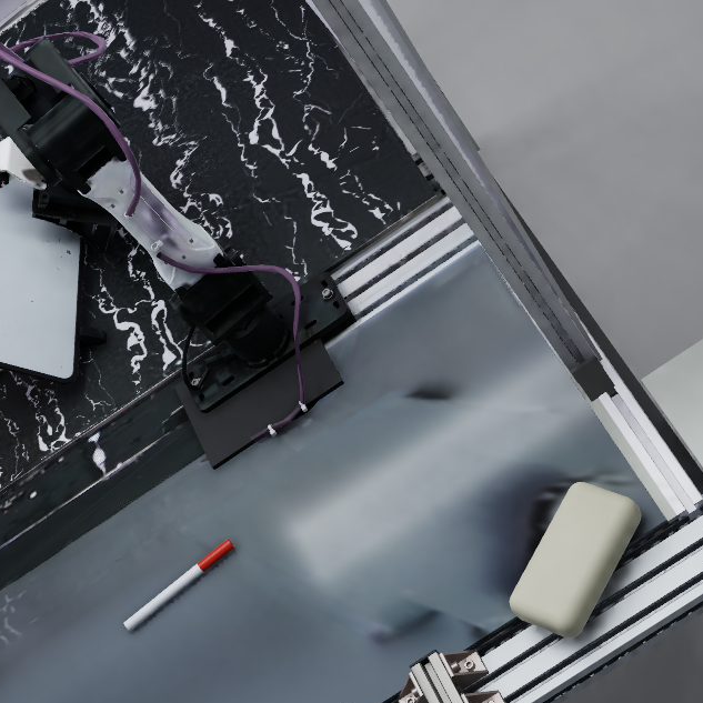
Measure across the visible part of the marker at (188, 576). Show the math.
True size: about 14.3 cm
Endpoints: (126, 627), (231, 542)
Size in the image = sqrt((231 - 126)^2 + (627 - 542)^2) = 135 px
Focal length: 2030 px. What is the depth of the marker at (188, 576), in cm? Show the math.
Distance = focal length * true size / size in the image = 2030 * 14.3 / 135 = 215.0 cm
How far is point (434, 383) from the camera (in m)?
2.108
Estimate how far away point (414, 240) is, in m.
2.225
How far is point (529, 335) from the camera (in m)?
2.079
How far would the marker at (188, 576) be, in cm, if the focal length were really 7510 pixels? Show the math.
Distance = focal length * true size / size in the image = 7510 * 14.3 / 135 = 795.5 cm
